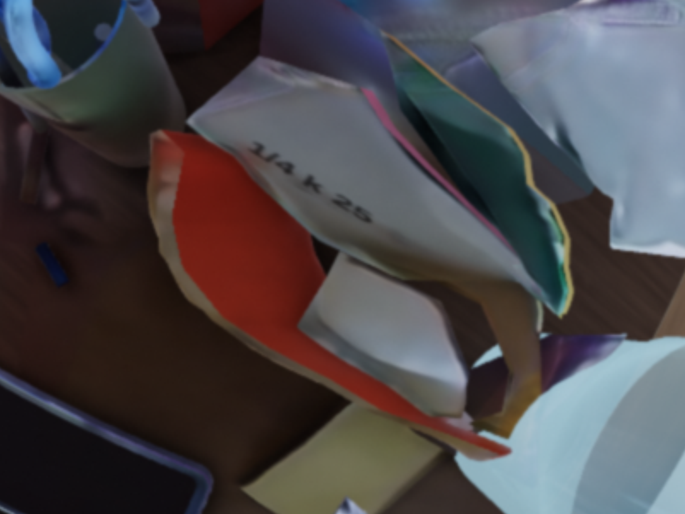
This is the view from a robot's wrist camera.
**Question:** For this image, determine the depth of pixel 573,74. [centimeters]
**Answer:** 15.7 centimetres.

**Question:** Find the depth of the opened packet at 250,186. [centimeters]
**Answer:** 22.0 centimetres.

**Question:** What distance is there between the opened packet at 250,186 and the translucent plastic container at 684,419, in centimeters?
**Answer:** 24.8 centimetres.

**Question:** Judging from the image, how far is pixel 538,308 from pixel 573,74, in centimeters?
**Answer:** 10.1 centimetres.

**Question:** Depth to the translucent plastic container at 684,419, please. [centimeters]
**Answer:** 24.5 centimetres.

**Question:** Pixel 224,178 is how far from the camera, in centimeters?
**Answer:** 20.9 centimetres.

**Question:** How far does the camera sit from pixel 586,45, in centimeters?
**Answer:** 15.1 centimetres.

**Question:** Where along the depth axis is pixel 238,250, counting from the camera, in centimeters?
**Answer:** 22.3 centimetres.

